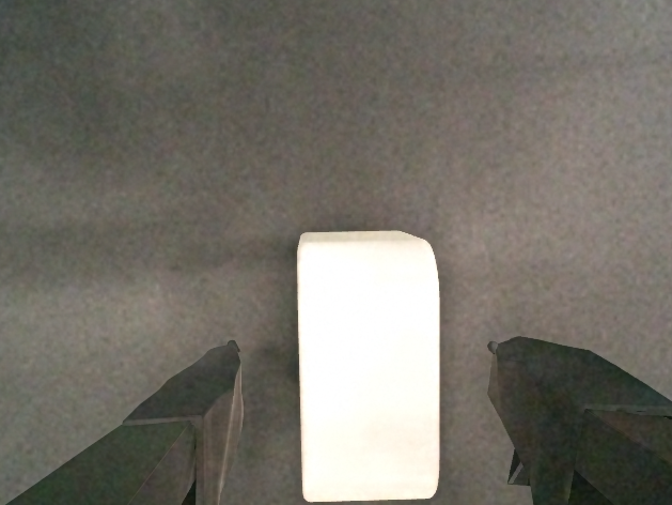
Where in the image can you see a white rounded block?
(379, 342)

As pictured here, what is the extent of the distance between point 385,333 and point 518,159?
6.3cm

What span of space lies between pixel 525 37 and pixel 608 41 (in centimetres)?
1.8

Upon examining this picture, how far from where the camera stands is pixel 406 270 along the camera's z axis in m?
0.085

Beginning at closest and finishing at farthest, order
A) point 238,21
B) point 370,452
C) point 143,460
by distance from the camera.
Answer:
point 143,460 → point 370,452 → point 238,21

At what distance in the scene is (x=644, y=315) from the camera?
13.2cm

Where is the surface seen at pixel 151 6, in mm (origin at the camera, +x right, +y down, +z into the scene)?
(-39, -52, 122)

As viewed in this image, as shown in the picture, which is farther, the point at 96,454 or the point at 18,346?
the point at 18,346

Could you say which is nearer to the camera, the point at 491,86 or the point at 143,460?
the point at 143,460

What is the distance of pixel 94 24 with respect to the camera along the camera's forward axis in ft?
0.398

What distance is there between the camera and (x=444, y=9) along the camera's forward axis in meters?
0.124

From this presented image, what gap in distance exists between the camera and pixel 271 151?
0.412 ft

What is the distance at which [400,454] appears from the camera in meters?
0.086

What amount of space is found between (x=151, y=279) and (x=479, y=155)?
7.7 centimetres

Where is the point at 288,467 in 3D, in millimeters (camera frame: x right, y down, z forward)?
(-11, 49, 132)

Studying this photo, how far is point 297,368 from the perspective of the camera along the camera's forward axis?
0.427 ft

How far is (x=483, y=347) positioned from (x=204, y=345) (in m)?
0.063

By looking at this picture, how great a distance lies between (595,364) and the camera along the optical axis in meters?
0.087
